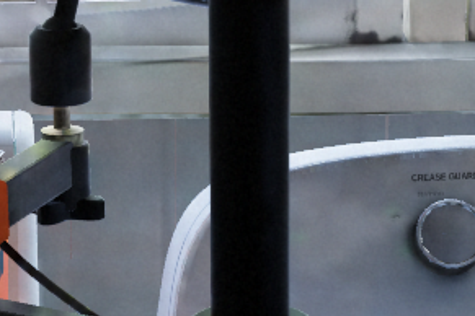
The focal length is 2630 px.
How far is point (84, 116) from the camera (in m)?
2.10
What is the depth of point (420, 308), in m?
1.87
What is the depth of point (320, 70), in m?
2.09
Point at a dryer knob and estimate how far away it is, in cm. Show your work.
Location: (436, 232)
Endpoints: (448, 200), (448, 276)
Size in the image = 276 - 200 = 76 px
Real size ≈ 5.4 cm
Depth = focal length · real size / size in the image = 2630 · 5.4 / 76 = 186.9 cm
